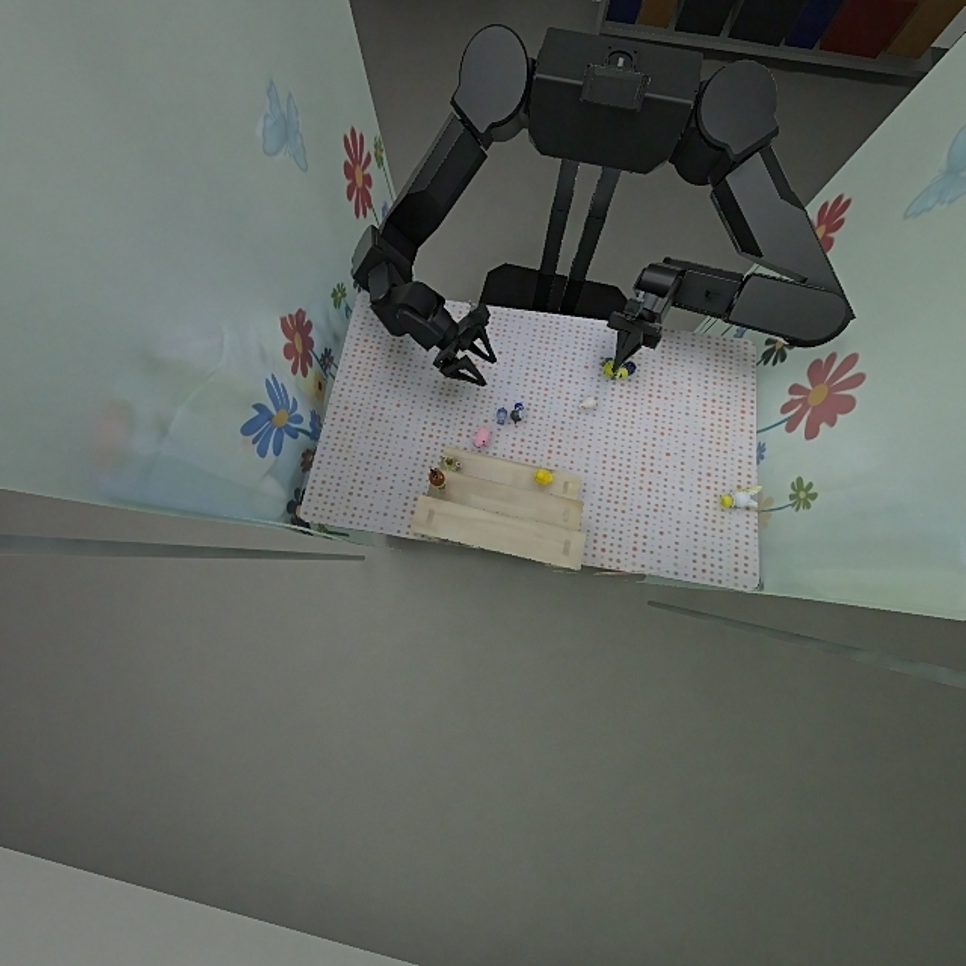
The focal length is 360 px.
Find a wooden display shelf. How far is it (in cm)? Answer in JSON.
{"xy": [510, 500], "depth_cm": 69.9}
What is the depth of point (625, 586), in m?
1.480
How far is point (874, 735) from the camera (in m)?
1.358
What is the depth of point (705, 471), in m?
0.822
